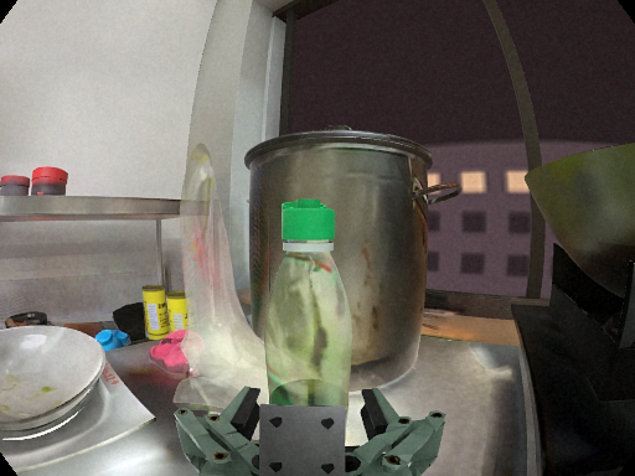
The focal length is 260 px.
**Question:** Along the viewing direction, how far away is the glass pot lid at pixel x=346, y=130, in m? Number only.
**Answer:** 0.279

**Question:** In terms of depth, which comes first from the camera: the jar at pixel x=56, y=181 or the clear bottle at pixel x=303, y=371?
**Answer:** clear bottle

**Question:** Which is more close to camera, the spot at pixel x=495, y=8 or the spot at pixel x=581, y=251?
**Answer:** spot at pixel x=581, y=251

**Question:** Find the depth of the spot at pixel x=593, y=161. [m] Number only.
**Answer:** 0.098

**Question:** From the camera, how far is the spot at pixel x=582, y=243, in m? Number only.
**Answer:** 0.141

